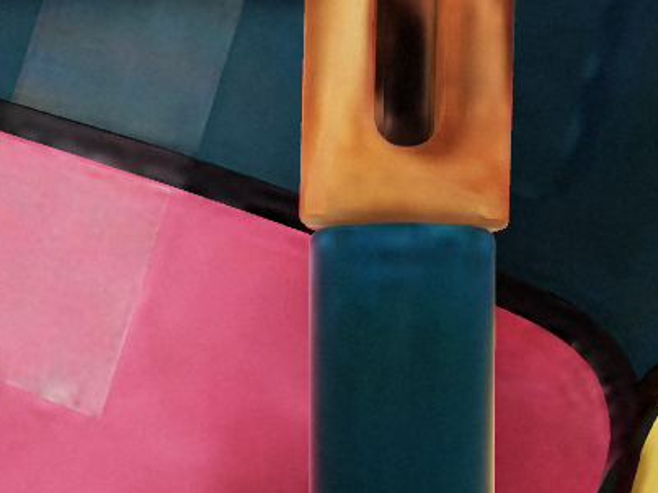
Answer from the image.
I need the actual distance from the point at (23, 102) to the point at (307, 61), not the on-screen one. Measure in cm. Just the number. 12.9
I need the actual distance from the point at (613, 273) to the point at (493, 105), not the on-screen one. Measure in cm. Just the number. 11.1
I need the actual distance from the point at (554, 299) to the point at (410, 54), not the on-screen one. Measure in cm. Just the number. 10.3
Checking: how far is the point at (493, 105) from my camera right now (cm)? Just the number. 8.5
